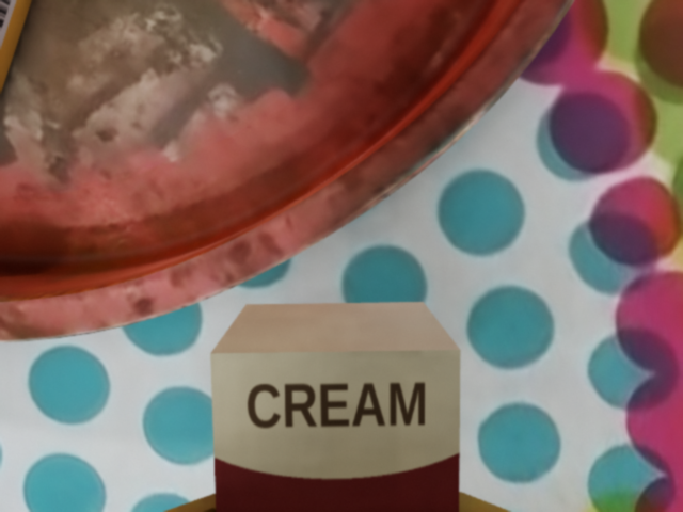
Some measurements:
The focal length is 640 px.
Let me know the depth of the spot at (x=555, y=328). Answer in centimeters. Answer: That's 19 cm.
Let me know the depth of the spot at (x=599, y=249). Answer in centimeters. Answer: That's 19 cm.
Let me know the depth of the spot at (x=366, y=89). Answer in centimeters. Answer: That's 18 cm.
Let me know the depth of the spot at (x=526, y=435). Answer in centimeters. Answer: That's 19 cm.
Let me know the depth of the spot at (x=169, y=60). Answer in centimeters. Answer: That's 18 cm.
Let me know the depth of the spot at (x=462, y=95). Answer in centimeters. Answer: That's 15 cm.
